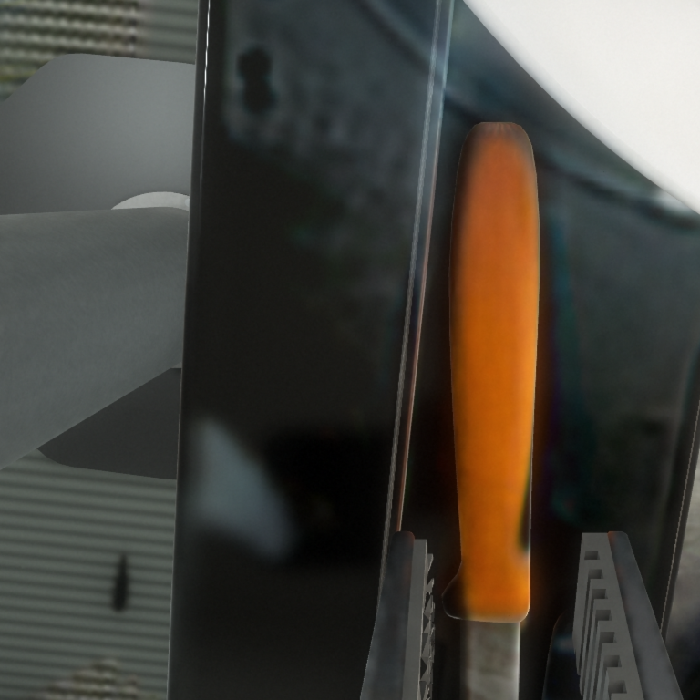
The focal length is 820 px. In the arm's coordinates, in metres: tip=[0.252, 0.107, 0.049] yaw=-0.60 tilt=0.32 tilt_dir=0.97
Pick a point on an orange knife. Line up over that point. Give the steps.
Orange knife: pixel (509, 345)
Spot straight below the gripper: (501, 524)
Error right in the image ≈ 0.002 m
Error up in the image ≈ 0.036 m
Image right, in the arm's axes = (cos(yaw), sin(yaw)) = (cos(-0.60), sin(-0.60)) = (0.825, -0.565)
Image up, in the arm's axes = (-sin(yaw), cos(yaw)) = (0.565, 0.825)
Move = error right × image right + error up × image up = 0.002 × (0.825, -0.565) + 0.036 × (0.565, 0.825) = (0.022, 0.029) m
New position = tip + move = (0.252, 0.107) + (0.022, 0.029) = (0.274, 0.136) m
Distance to move = √(0.022² + 0.029²) = 0.036 m
Lined up before moving (within 0.02 m)? 0.036 ≥ 0.02, so no
